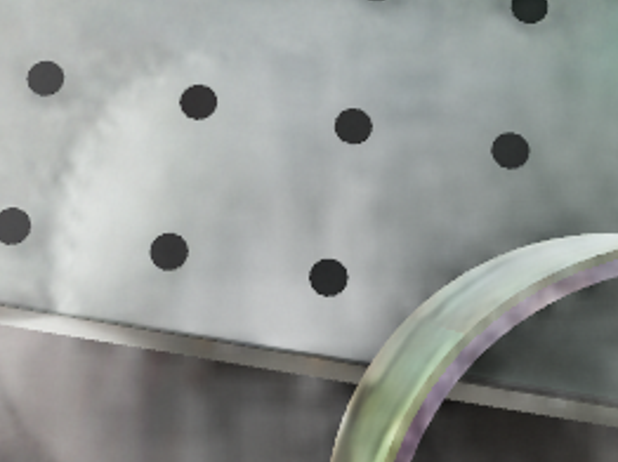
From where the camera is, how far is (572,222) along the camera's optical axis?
13.9 cm

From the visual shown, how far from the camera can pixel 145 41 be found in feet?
0.466

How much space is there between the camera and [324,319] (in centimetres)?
13.2

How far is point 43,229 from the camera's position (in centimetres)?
13.2

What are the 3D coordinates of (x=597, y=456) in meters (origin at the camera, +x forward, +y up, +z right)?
(0.142, -0.038, 0.048)

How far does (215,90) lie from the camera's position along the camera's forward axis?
5.54 inches

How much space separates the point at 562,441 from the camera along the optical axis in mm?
143

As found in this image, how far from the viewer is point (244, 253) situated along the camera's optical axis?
0.134 metres

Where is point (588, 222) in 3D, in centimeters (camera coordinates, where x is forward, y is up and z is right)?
(14.0, 0.1, 4.4)

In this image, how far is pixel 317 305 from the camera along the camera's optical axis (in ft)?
0.435

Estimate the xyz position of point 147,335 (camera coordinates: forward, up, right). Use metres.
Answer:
(0.133, -0.017, -0.026)

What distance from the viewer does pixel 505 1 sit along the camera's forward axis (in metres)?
0.149
